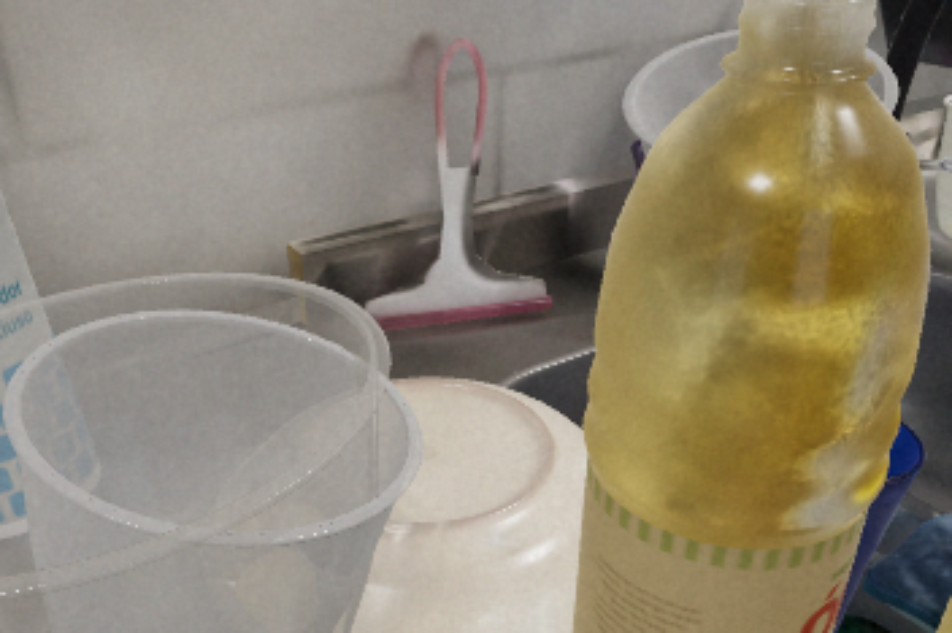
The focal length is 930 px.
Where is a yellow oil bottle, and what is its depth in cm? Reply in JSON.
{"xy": [774, 307], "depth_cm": 18.9}
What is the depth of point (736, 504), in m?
0.21
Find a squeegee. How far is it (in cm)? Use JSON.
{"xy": [471, 277], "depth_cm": 57.3}
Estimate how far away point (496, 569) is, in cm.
35.4
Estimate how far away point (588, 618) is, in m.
0.27
